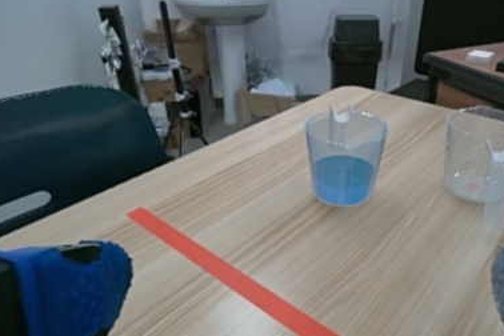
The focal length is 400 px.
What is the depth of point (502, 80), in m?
0.827
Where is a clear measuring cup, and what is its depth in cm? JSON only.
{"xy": [498, 154], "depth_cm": 42.4}
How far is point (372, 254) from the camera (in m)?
0.398
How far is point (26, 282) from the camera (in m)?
0.073
